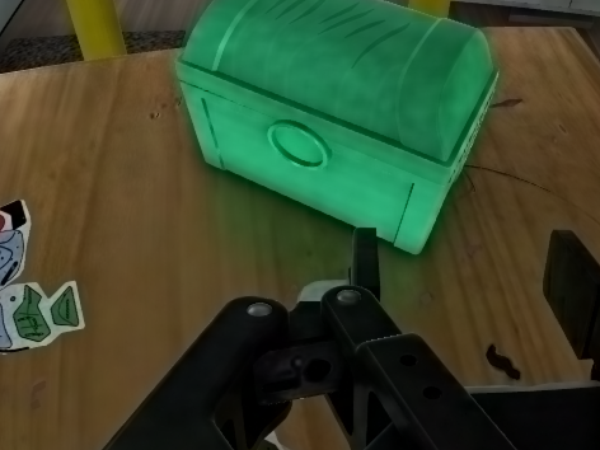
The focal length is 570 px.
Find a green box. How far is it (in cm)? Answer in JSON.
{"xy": [256, 70], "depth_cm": 23.9}
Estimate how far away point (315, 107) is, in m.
0.238
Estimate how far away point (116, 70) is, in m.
0.359
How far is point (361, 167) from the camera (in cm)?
24.8
